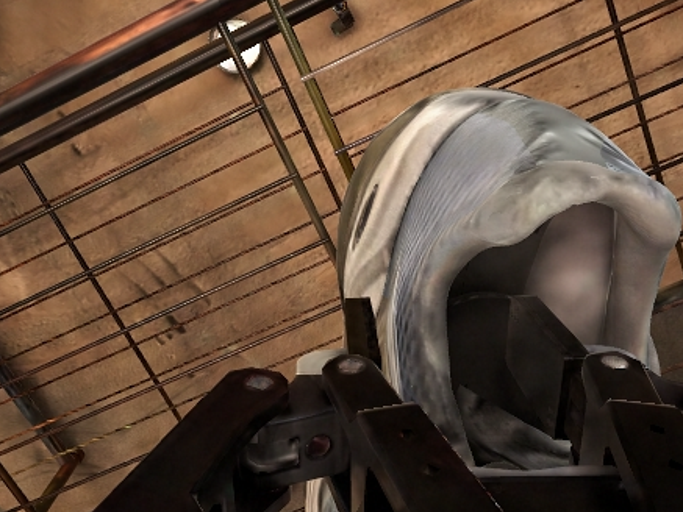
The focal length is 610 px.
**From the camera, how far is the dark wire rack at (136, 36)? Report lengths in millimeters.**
219

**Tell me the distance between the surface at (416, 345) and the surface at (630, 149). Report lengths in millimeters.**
468

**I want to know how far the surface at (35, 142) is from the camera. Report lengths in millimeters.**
397

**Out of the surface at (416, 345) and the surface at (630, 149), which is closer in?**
surface at (416, 345)

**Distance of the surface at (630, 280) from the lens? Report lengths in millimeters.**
174

